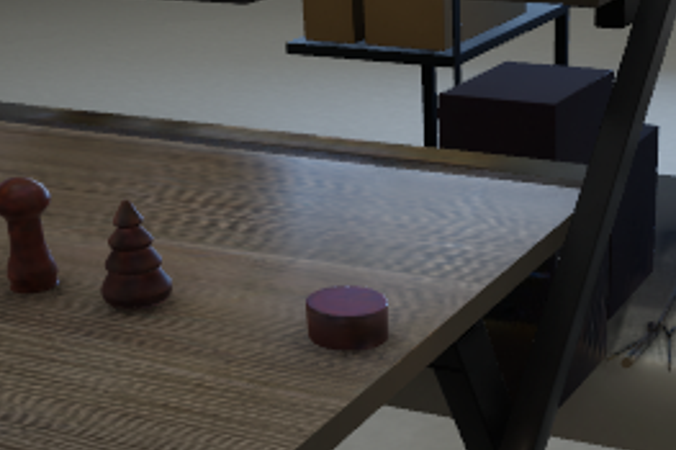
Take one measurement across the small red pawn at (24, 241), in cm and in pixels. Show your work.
True size ≈ 5.8 cm
Edges: (17, 177), (30, 292)
Apparent size = √((30 − 17)² + (292 − 177)²) = 116 px
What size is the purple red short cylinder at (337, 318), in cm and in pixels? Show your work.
True size ≈ 3.8 cm
Edges: (305, 318), (387, 318)
Apparent size = 387 − 305 = 82 px
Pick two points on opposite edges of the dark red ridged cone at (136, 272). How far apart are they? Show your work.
True size ≈ 4.7 cm
Edges: (136, 210), (136, 307)
Apparent size = 307 − 210 = 97 px
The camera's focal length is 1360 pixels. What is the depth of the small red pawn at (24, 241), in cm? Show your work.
Depth = focal length × true size / apparent size = 1360 × 5.8 / 116 = 68.0 cm
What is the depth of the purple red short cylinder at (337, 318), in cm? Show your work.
Depth = focal length × true size / apparent size = 1360 × 3.8 / 82 = 63.0 cm
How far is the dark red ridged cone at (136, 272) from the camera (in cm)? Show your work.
Depth = focal length × true size / apparent size = 1360 × 4.7 / 97 = 65.9 cm
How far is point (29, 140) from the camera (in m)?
0.96
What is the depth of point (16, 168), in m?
0.89
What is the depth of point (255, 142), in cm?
92.4
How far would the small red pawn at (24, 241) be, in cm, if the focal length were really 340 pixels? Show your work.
Depth = focal length × true size / apparent size = 340 × 5.8 / 116 = 17.0 cm
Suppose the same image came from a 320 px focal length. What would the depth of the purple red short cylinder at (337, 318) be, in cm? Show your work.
Depth = focal length × true size / apparent size = 320 × 3.8 / 82 = 14.8 cm
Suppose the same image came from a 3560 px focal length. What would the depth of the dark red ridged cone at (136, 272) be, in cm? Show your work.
Depth = focal length × true size / apparent size = 3560 × 4.7 / 97 = 172.5 cm
